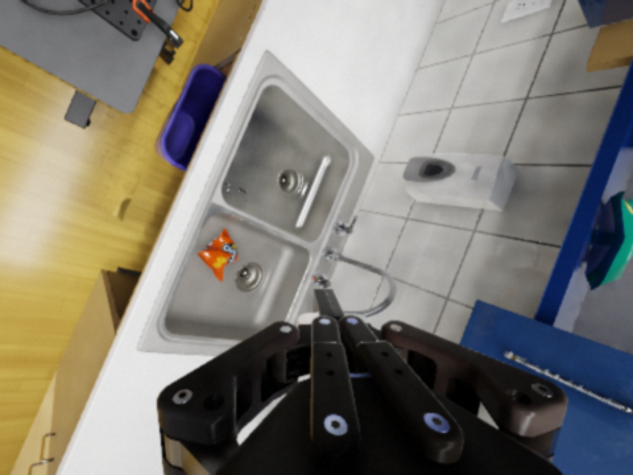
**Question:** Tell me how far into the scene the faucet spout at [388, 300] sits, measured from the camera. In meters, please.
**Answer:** 0.730

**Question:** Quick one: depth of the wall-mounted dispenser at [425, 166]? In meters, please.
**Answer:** 0.842

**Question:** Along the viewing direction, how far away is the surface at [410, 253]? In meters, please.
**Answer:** 0.901

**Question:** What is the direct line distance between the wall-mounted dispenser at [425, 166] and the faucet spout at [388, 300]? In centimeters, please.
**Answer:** 40.7

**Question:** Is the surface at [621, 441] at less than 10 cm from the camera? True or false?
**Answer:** false

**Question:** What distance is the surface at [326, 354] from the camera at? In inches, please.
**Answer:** 3.7

